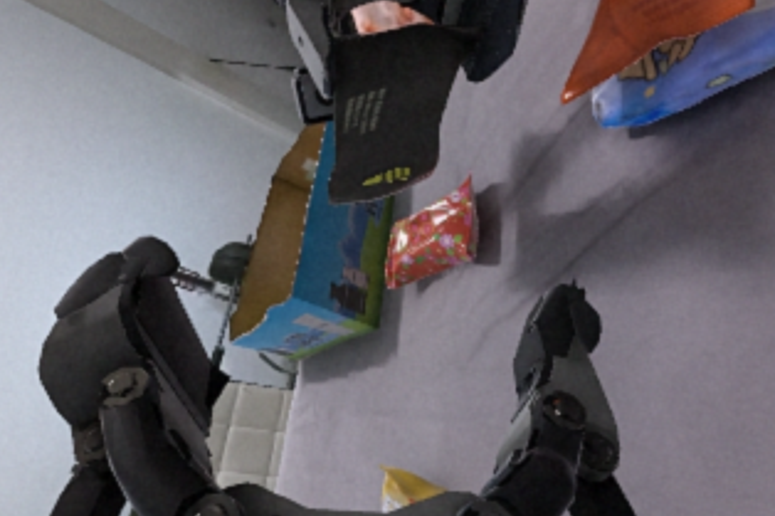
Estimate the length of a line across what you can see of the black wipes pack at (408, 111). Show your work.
Physical span: about 10.5 cm
Edges: (408, 25), (408, 187)
Span in the image = 187 - 25 = 162 px
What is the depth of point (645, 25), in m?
0.18
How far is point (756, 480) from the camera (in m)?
0.15
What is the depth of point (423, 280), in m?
0.39
